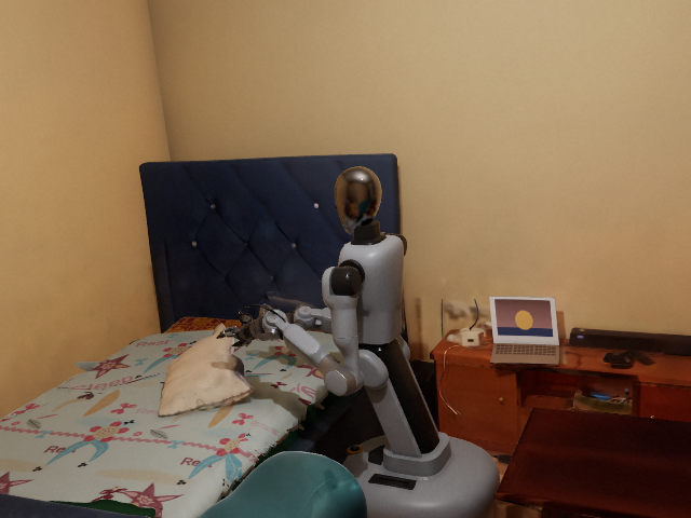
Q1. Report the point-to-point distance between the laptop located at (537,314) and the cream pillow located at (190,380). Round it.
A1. 1.5 m

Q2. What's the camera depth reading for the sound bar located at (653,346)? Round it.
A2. 3.4 m

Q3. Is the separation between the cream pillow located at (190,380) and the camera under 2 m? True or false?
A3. false

